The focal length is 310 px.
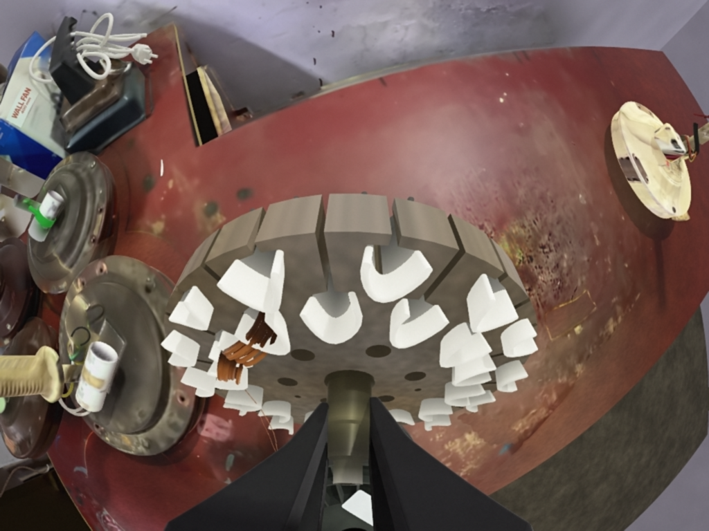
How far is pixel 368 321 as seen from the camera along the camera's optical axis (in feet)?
0.268

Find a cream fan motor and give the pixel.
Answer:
(639,133)

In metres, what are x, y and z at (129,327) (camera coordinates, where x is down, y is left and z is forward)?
(0.058, 0.210, 0.227)

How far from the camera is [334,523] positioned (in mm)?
163

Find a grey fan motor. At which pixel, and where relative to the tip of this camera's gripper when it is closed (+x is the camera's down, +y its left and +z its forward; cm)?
(64, 242), offset (-8.4, 37.2, 16.4)

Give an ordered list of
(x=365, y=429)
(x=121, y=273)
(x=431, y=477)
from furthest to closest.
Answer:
1. (x=121, y=273)
2. (x=365, y=429)
3. (x=431, y=477)

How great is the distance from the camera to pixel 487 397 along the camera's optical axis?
0.117 m

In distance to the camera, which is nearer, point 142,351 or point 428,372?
point 428,372

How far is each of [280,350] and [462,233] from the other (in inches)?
2.23

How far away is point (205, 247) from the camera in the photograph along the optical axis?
0.075m

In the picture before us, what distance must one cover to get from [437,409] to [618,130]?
512 mm

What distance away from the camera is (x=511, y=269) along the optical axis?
7.6 cm

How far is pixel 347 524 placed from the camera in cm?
16.3

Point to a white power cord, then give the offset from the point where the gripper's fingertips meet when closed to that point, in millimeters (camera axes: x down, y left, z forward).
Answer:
[142,52], offset (-425, 366, 244)

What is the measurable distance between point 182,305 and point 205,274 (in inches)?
0.65

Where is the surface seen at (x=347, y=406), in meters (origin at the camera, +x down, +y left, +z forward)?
(0.047, 0.002, 0.093)

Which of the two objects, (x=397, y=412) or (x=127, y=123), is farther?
(x=127, y=123)

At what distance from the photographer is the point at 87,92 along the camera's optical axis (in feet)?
0.976

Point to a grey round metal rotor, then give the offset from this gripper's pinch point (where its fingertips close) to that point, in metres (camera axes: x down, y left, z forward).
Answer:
(443, 338), offset (-0.032, -0.029, -0.016)

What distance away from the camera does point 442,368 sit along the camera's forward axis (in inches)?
4.04

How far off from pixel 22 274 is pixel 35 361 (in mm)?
336
